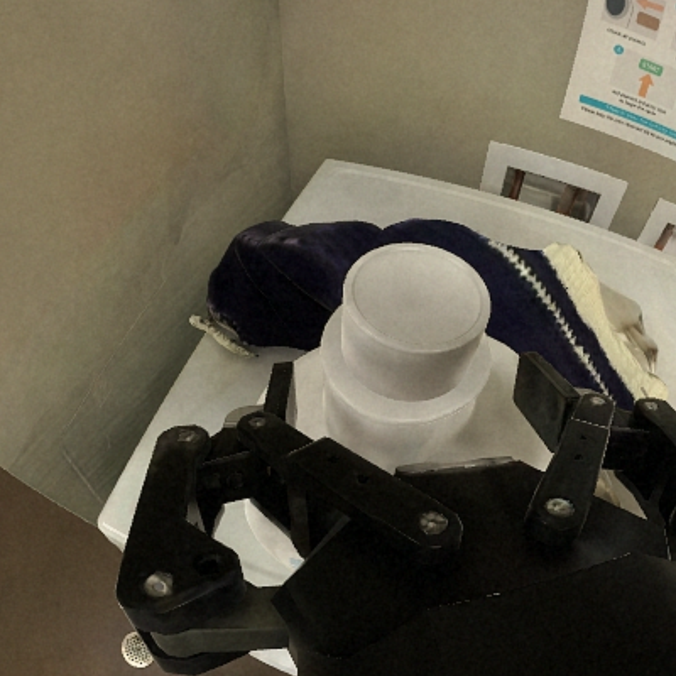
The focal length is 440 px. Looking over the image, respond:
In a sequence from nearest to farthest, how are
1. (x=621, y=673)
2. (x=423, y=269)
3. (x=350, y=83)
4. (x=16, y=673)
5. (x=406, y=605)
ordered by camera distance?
(x=621, y=673) → (x=406, y=605) → (x=423, y=269) → (x=350, y=83) → (x=16, y=673)

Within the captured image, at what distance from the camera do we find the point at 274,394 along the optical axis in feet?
0.44

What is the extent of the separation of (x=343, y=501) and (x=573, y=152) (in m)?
0.82

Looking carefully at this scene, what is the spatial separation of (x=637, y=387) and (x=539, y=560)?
1.257 feet

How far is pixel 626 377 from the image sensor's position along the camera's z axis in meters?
0.35

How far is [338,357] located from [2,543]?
193.9cm

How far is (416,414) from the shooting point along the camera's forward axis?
0.14 m

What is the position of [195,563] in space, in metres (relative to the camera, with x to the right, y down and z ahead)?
(-0.026, 0.041, 0.070)

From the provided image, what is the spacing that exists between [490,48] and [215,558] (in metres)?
0.78

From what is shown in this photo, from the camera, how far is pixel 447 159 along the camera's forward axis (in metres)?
0.79

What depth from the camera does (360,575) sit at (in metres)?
0.07

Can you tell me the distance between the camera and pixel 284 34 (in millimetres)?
678

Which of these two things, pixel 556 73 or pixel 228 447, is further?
pixel 556 73

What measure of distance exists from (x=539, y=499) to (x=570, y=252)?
37.2 cm

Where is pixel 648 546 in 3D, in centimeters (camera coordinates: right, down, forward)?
(6.3, 4.2, 6.8)

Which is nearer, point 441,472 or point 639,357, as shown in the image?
point 441,472

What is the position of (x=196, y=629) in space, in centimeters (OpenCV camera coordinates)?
(-2.5, 5.2, 6.4)

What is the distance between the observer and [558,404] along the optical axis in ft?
0.42

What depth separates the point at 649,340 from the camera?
0.44 metres

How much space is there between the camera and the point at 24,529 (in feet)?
4.39

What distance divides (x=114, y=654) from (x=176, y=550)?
1.62m

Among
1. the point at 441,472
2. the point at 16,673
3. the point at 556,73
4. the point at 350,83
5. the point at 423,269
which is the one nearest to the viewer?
the point at 441,472

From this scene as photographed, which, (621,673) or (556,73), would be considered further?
(556,73)
